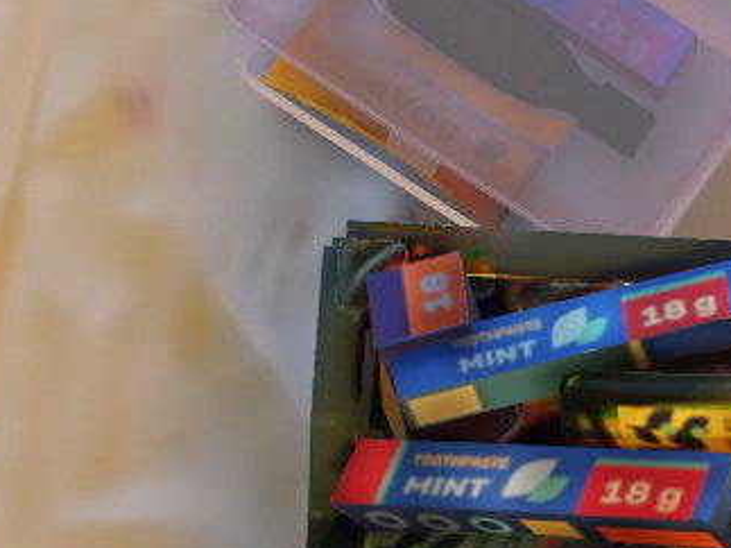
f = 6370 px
dist the packed clear container at [367, 7] to the blue toothpaste box at [496, 492] = 0.8 feet
the point at [354, 295] / the point at [44, 55] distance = 1.0 feet
point-to-point distance the point at [12, 263]–the point at [655, 259] = 1.1 feet
the packed clear container at [367, 7] depth (from camera) = 6.9 feet
d(the point at [392, 381], the point at [612, 535]) = 0.3 feet
distance from camera to the point at [132, 481] = 7.1 feet
the blue toothpaste box at [496, 492] range from camera = 6.2 feet
camera range to the point at [655, 259] = 6.3 feet
